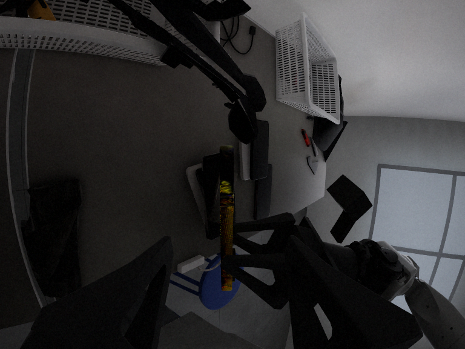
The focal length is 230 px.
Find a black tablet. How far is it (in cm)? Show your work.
Position in the image: (212, 176)
Endpoints: (210, 154), (211, 240)
Span in the image = √((211 − 210)² + (240 − 154)²) = 86 px
True span ≈ 16.5 cm
Distance from the camera = focal length × true span / span in the image = 230 × 16.5 / 86 = 44.1 cm
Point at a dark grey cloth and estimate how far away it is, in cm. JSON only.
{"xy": [57, 255], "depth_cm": 22.7}
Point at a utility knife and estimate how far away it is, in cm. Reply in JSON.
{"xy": [227, 199], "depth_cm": 17.6}
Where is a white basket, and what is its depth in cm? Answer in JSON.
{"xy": [111, 44], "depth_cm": 18.7}
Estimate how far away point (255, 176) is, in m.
0.549
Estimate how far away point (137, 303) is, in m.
0.514
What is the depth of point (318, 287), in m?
0.068
